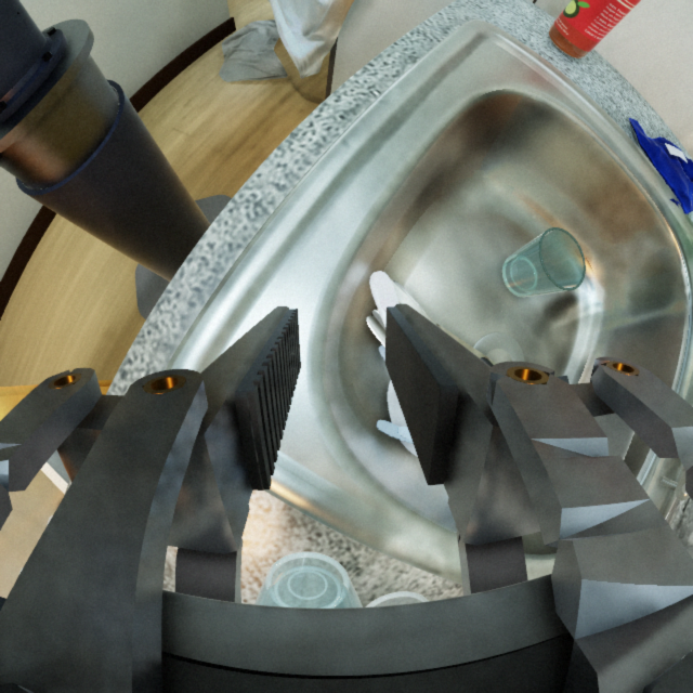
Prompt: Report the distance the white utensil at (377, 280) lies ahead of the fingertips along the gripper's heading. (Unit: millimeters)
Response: 242 millimeters.

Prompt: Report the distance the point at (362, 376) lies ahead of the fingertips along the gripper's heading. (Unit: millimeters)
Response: 226 millimeters.

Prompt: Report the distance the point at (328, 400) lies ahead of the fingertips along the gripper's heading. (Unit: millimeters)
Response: 84 millimeters.

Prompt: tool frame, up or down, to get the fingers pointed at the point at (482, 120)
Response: Up.

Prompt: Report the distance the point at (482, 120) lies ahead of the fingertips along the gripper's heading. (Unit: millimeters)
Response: 227 millimeters.

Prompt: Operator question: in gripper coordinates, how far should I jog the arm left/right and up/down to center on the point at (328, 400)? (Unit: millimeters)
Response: Left: 8 millimeters / down: 66 millimeters.

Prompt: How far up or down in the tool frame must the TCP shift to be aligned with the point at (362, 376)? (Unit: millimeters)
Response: Down: 111 millimeters.

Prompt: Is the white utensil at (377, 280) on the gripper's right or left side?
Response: Right.

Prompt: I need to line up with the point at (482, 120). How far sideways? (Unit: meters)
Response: Right: 0.148 meters.

